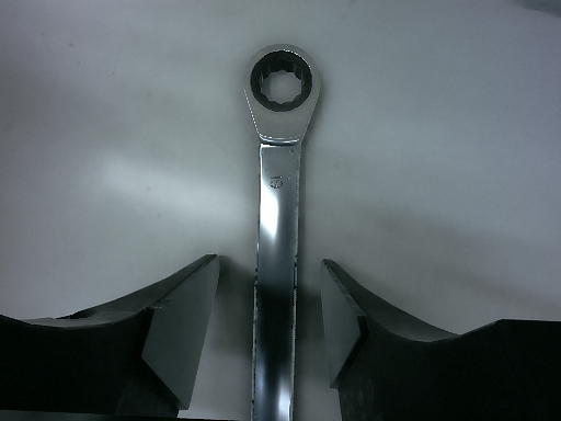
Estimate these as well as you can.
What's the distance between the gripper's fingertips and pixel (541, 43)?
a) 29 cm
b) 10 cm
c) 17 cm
c)
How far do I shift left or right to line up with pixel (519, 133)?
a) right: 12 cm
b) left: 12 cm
a)
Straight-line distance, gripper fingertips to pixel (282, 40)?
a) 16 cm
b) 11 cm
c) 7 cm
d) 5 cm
b)
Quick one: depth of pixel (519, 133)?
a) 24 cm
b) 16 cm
b)
